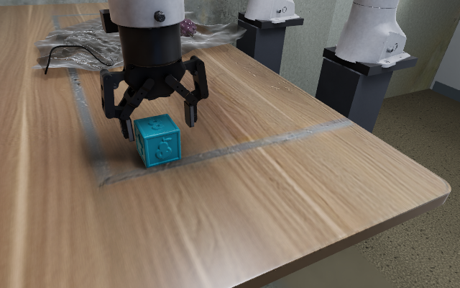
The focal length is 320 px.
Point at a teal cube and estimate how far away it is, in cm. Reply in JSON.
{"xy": [164, 148], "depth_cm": 46.6}
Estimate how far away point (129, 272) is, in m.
0.330
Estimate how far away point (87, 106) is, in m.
0.621
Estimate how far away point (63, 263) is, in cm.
33.5
